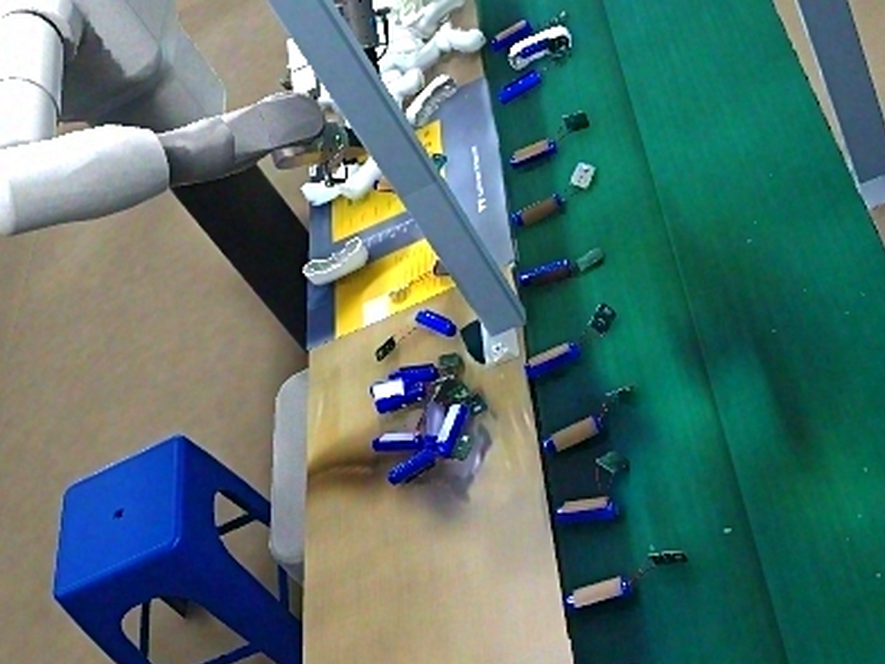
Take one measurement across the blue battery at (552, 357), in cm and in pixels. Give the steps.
Physical size ≈ 6.7 cm
Edge pixels: (526, 370), (577, 347)
Size in the image = √((577 - 526)² + (370 - 347)²) = 56 px
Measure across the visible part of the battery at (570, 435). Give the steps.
Physical size ≈ 6.7 cm
Edge pixels: (546, 447), (600, 422)
Size in the image = √((600 - 546)² + (447 - 422)²) = 60 px
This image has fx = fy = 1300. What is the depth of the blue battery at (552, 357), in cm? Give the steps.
Depth = focal length · physical size / size in the image = 1300 · 6.7 / 56 = 155.5 cm
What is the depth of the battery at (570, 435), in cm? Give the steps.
Depth = focal length · physical size / size in the image = 1300 · 6.7 / 60 = 145.2 cm
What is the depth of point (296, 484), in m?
2.41
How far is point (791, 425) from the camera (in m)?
1.35
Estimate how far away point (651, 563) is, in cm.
133.2
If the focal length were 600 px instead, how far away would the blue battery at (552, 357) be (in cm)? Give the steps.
Depth = focal length · physical size / size in the image = 600 · 6.7 / 56 = 71.8 cm
